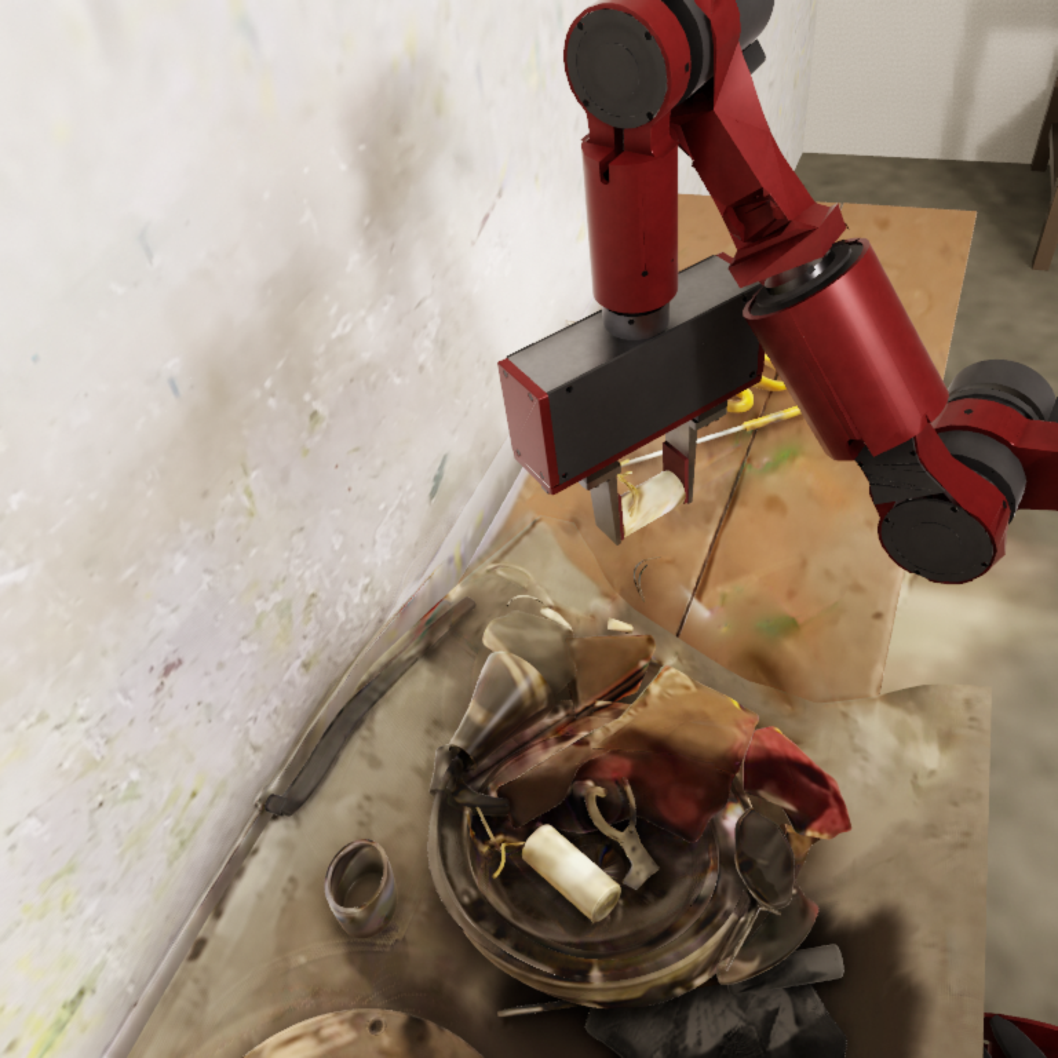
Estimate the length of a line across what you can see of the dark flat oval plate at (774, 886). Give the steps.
Actual size ~ 8.4 cm
Opposite edges: (763, 972), (782, 829)
Size in the image = sqrt((782 - 763)**2 + (972 - 829)**2) = 144 px
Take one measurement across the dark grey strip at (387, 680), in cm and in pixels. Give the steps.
Actual size ~ 21.9 cm
Opposite edges: (272, 813), (452, 606)
Size in the image = sqrt((452 - 272)**2 + (813 - 606)**2) = 274 px
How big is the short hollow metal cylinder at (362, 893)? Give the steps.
Actual size ~ 6.0 cm
Opposite edges: (344, 846), (378, 932)
Size in the image = sqrt((378 - 344)**2 + (932 - 846)**2) = 92 px
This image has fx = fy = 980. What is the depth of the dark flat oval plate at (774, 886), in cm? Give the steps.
Depth = focal length * actual size / size in the image = 980 * 8.4 / 144 = 57.2 cm
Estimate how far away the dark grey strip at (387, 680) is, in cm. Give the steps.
Depth = focal length * actual size / size in the image = 980 * 21.9 / 274 = 78.3 cm
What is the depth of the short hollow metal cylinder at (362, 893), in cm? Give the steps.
Depth = focal length * actual size / size in the image = 980 * 6.0 / 92 = 63.9 cm
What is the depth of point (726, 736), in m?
0.660
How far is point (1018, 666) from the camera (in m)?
1.329
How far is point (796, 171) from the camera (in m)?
2.294
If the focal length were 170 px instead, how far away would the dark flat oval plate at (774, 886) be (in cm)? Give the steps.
Depth = focal length * actual size / size in the image = 170 * 8.4 / 144 = 9.9 cm
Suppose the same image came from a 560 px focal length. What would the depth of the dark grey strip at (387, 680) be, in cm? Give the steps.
Depth = focal length * actual size / size in the image = 560 * 21.9 / 274 = 44.8 cm
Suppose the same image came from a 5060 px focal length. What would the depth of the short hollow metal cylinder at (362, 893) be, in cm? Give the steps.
Depth = focal length * actual size / size in the image = 5060 * 6.0 / 92 = 330.0 cm
